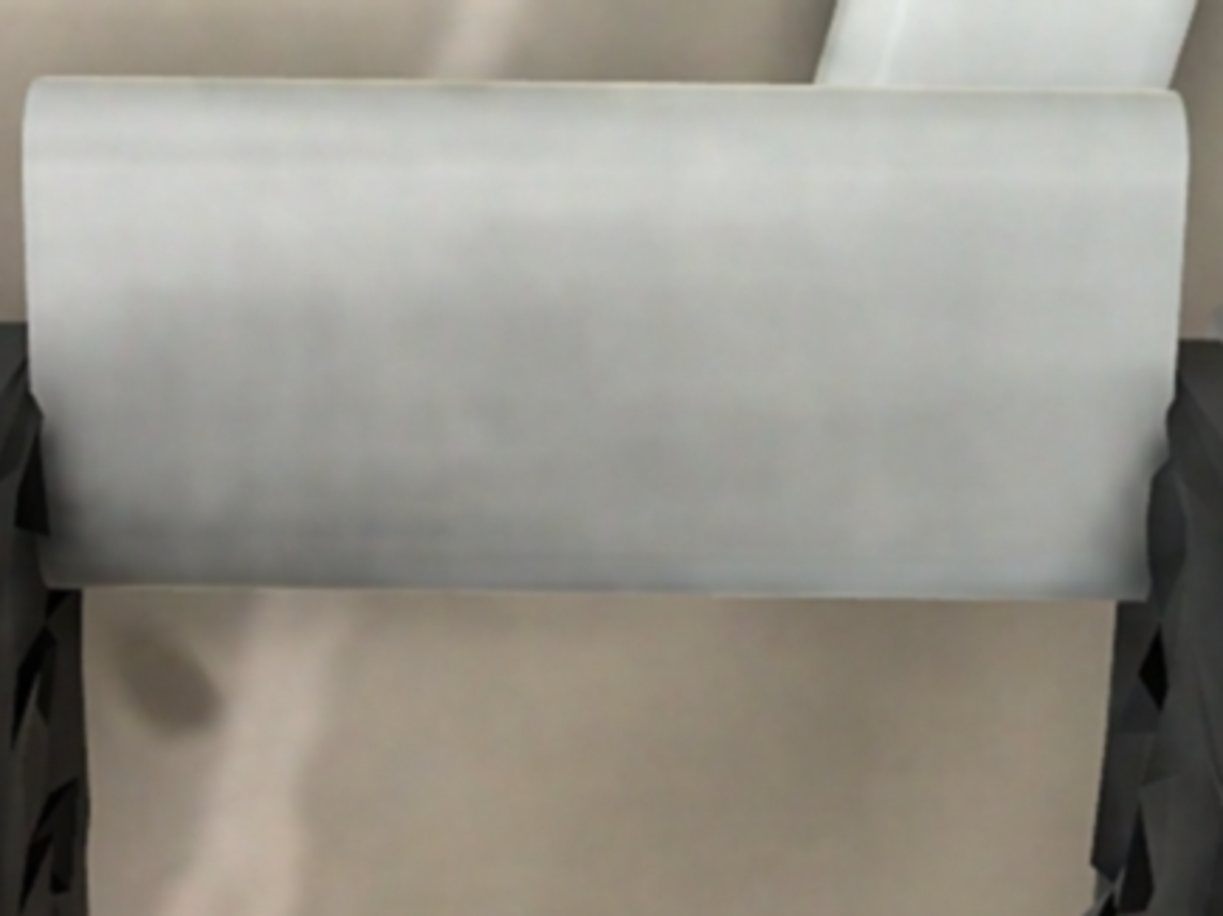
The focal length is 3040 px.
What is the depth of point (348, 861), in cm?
14.0
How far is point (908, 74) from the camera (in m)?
0.126
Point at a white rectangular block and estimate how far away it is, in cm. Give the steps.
Pixel: (610, 393)
Edges: (28, 331), (1177, 345)
Apparent size = sqrt((1177 - 28)^2 + (345 - 331)^2) = 1149 px
Real size ≈ 3.2 cm
Distance = focal length * real size / apparent size = 3040 * 3.2 / 1149 = 8.5 cm
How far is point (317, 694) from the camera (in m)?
0.138
